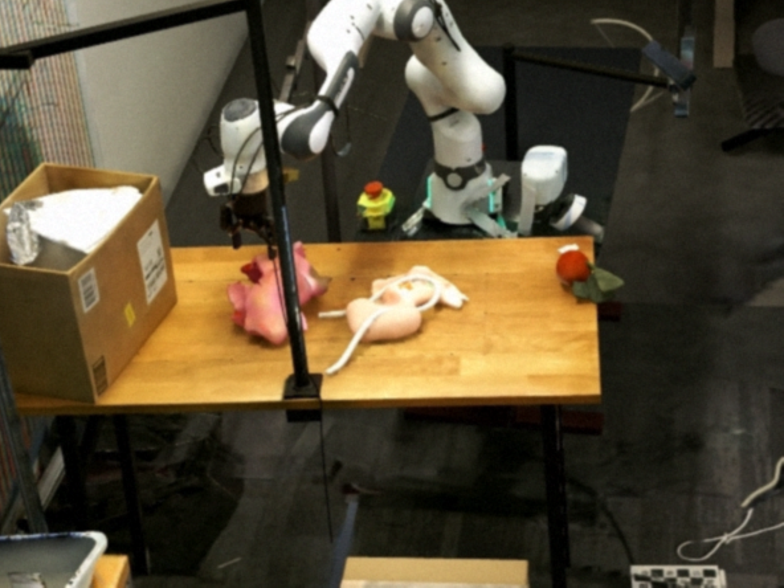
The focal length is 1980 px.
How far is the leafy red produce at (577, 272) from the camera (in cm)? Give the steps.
True size ≈ 13.9 cm
Opposite edges: (559, 258), (611, 298)
Size in the image = √((611 - 559)² + (298 - 258)²) = 66 px
Depth = focal length × true size / size in the image = 1980 × 13.9 / 66 = 417.0 cm
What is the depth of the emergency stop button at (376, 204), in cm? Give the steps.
True size ≈ 12.1 cm
Opposite edges: (376, 181), (376, 232)
Size in the image = 232 - 181 = 51 px
Depth = focal length × true size / size in the image = 1980 × 12.1 / 51 = 469.8 cm
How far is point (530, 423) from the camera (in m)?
5.195
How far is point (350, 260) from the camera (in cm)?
434.4
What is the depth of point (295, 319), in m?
3.847
